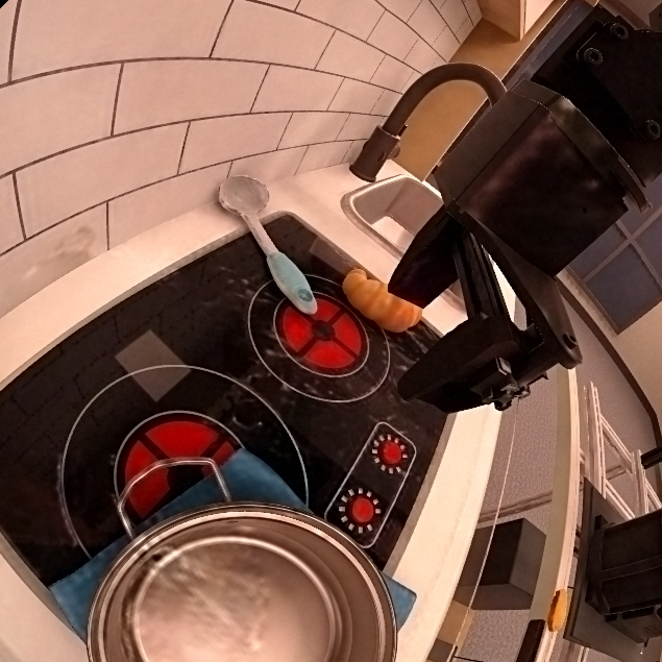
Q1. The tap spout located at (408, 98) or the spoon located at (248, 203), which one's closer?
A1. Of the spoon located at (248, 203) and the tap spout located at (408, 98), the one in front from the camera's view is the spoon.

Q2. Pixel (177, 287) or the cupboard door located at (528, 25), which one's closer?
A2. Of the cupboard door located at (528, 25) and pixel (177, 287), the one in front from the camera's view is pixel (177, 287).

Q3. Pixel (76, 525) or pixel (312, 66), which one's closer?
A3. Of pixel (312, 66) and pixel (76, 525), the one in front from the camera's view is pixel (76, 525).

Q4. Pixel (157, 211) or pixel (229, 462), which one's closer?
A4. Of pixel (229, 462) and pixel (157, 211), the one in front from the camera's view is pixel (229, 462).

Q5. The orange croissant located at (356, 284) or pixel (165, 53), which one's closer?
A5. Of pixel (165, 53) and the orange croissant located at (356, 284), the one in front from the camera's view is pixel (165, 53).

